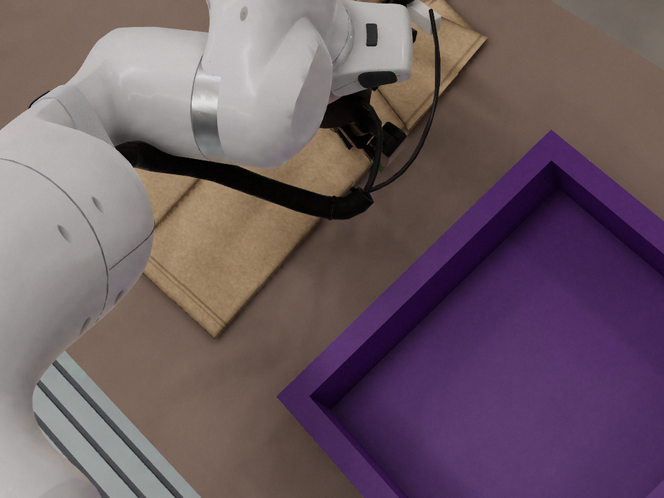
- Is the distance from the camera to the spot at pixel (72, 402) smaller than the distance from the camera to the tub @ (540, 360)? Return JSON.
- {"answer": false}
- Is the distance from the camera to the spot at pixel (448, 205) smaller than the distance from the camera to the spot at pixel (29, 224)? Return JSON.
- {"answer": false}
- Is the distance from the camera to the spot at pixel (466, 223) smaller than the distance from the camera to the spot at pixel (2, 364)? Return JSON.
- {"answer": false}
